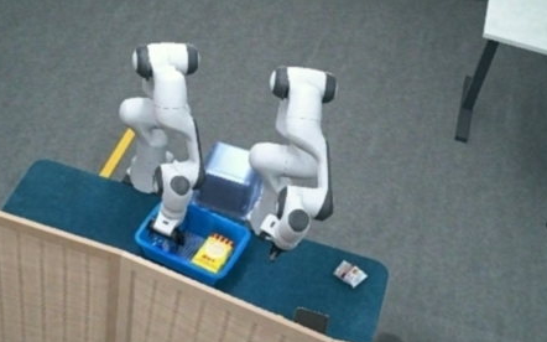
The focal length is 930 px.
Can you tell how far the point at (160,324) is from the camera? No need to be exact. 2.1 m
Between the point at (41,319) and the white snack packet seen at (355,278), which is further from where the shot was taken? the white snack packet seen at (355,278)
Work out how far the point at (181,170) is from the camera's viewpoint. No need to be exact. 3.1 m
Guess how far the point at (228,182) is from the lens. No need to be exact. 3.6 m
